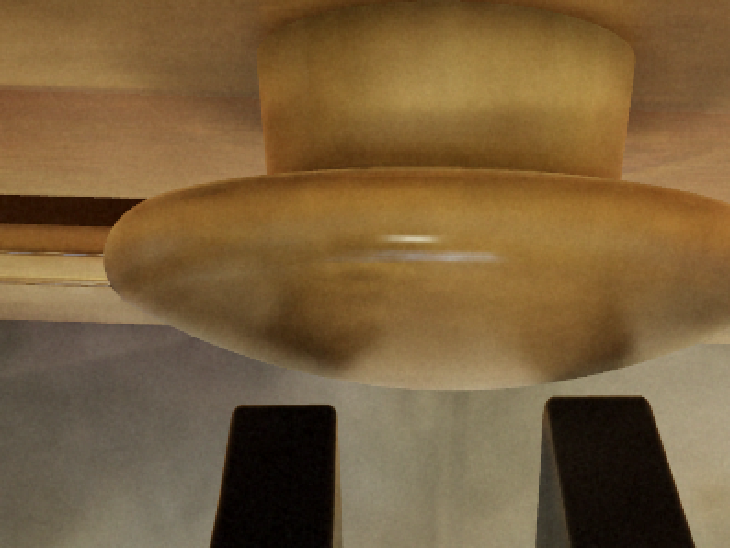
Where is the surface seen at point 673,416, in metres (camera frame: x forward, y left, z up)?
(0.770, -0.184, -0.085)

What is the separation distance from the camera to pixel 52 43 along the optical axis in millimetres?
91

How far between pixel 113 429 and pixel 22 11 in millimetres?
706

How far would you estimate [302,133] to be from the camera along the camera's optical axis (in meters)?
0.084

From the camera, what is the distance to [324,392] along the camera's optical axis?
2.537 ft

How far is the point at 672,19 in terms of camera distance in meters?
0.083

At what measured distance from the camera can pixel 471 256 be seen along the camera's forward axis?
6.9 cm

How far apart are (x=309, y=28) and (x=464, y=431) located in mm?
697

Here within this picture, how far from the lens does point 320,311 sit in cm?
7.5

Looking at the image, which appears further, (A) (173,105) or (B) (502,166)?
(A) (173,105)

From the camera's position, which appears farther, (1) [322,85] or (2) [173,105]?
(2) [173,105]

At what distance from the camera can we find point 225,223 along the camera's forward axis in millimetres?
72

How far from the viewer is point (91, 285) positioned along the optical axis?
465 mm

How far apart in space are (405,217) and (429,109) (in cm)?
1.4

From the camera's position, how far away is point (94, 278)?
0.463 m

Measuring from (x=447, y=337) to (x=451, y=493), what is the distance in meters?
0.702

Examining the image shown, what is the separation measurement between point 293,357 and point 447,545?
0.696m

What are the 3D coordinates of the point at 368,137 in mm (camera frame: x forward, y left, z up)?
(81, 0, 8)

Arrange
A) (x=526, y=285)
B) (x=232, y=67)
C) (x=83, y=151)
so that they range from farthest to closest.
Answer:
1. (x=83, y=151)
2. (x=232, y=67)
3. (x=526, y=285)

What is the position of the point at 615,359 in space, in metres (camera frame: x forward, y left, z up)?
(0.083, -0.016, -0.005)

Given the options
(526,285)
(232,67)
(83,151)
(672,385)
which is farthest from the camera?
(672,385)

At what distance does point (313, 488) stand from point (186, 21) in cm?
3.2

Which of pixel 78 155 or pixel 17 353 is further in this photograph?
pixel 17 353
